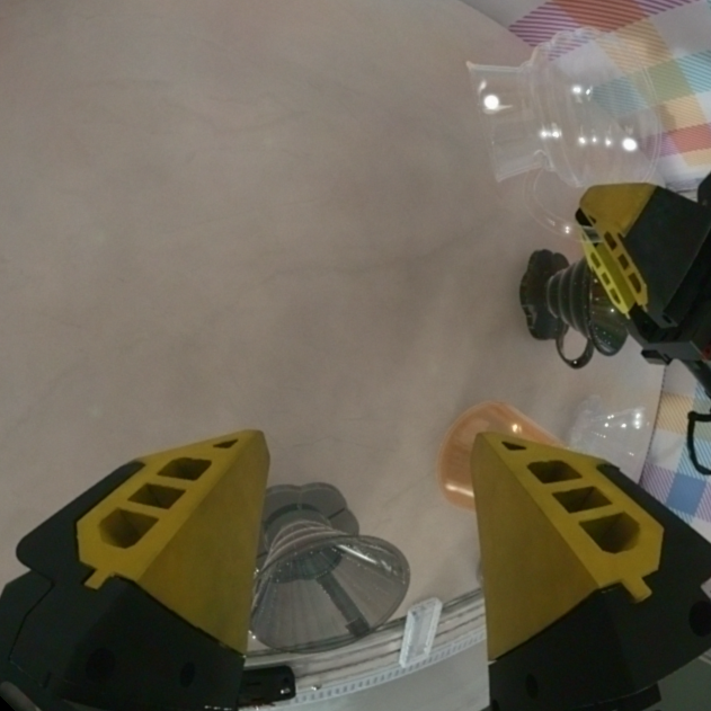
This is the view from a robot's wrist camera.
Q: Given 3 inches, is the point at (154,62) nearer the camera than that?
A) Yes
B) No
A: B) No
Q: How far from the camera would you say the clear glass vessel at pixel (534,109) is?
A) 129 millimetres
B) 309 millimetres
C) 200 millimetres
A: A) 129 millimetres
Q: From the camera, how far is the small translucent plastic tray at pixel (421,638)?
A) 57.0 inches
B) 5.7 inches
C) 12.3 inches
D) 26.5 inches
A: C) 12.3 inches
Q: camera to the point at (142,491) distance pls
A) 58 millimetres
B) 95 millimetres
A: A) 58 millimetres
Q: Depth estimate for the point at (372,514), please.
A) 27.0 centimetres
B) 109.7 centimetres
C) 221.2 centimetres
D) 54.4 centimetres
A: A) 27.0 centimetres
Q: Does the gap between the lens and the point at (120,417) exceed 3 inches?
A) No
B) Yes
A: B) Yes
